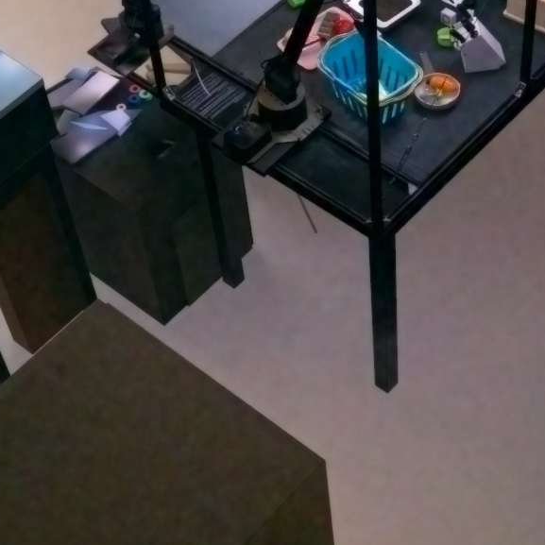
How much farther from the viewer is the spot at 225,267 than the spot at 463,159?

Roughly 0.70 m.

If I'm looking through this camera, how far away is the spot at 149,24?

The camera is 3.59 m from the spot at 149,24.

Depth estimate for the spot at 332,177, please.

Roughly 3.60 m from the viewpoint.

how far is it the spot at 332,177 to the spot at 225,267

That's roughly 0.79 m.

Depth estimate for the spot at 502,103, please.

Somewhere near 3.71 m.

